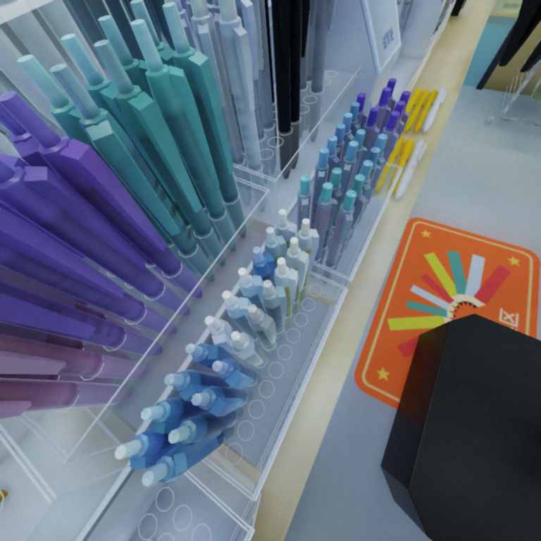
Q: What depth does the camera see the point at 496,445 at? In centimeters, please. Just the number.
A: 60
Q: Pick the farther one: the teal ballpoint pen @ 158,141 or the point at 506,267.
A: point at 506,267
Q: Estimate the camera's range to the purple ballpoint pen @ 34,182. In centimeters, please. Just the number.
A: 7
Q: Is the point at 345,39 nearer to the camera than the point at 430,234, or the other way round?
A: point at 345,39
